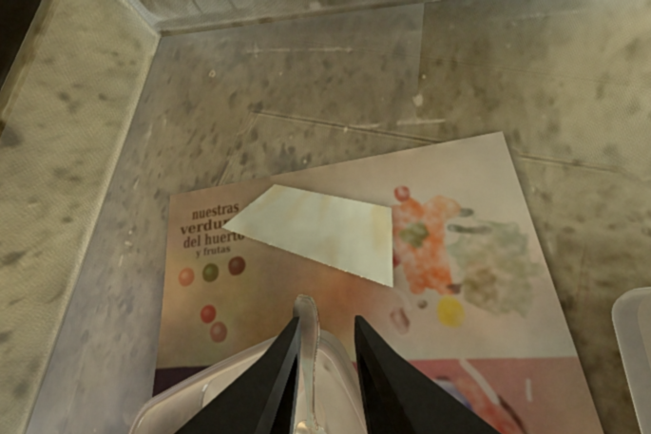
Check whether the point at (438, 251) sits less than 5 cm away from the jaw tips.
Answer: No
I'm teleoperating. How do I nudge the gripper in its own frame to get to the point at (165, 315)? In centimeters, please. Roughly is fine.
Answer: left by 14; down by 6; forward by 7
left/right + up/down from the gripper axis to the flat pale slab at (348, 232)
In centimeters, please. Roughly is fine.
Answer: right by 2; up by 2
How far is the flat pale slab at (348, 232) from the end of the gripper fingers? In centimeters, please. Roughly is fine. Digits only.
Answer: 8
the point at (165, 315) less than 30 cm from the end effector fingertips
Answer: Yes
